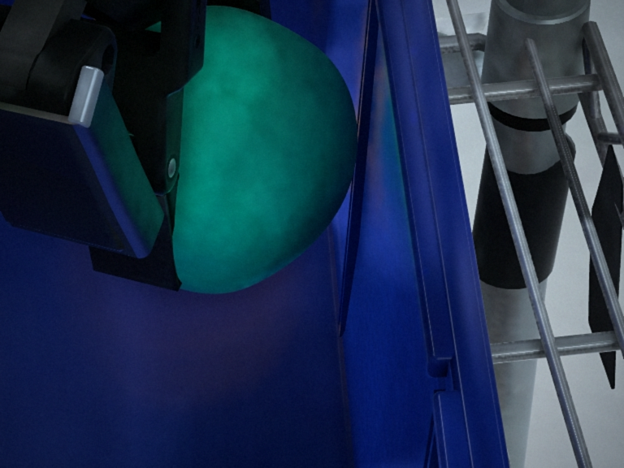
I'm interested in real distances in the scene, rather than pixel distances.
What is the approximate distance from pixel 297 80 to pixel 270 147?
18 millimetres

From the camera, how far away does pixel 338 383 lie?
50.6 centimetres

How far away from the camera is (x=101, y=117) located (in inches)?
13.80

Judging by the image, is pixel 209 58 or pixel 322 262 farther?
pixel 322 262

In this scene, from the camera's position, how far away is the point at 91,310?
0.52 m

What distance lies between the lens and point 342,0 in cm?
53.0

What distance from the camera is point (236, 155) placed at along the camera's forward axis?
42.2cm

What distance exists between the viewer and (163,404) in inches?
19.75

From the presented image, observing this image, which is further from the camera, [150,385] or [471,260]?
[150,385]

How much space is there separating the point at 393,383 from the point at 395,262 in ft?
0.09

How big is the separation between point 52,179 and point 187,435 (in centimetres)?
14.0

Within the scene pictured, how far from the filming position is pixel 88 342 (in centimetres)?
51.7

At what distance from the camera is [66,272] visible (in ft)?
1.75

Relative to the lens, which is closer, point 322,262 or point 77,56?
point 77,56

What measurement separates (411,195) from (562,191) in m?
0.30

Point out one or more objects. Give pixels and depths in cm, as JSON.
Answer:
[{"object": "teal ball", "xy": [296, 158], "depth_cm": 42.8}]

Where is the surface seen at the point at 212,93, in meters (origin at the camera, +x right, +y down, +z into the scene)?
(-0.021, -0.030, 0.421)

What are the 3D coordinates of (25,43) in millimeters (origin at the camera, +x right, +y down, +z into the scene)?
(-52, -34, 351)
